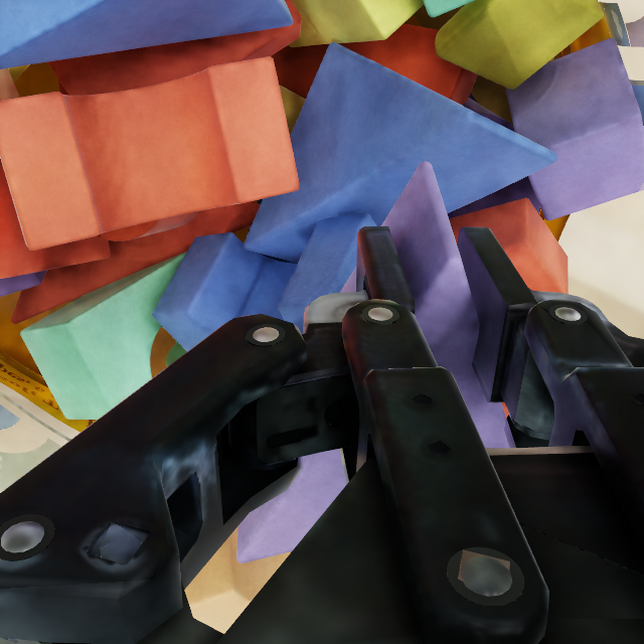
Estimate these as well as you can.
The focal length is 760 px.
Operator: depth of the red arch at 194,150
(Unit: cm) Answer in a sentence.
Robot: Its depth is about 21.6 centimetres.
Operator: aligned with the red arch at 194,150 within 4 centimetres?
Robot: no
